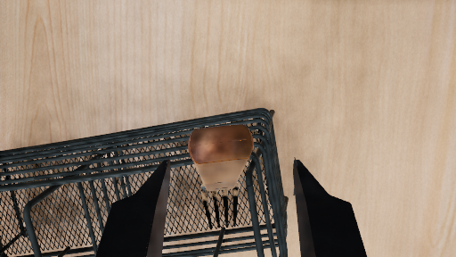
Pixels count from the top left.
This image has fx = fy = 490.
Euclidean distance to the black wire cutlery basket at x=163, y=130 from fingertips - 13.1 cm
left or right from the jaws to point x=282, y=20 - right
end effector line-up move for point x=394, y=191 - right by 11.4 cm and down by 10.9 cm
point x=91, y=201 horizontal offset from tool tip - left by 10.3 cm
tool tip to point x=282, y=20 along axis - 17.3 cm
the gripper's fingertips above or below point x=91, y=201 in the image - above
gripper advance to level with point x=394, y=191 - 13.1 cm
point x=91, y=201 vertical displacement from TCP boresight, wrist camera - down by 13.2 cm
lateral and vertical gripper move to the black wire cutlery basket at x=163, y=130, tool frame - left by 3.9 cm and down by 5.1 cm
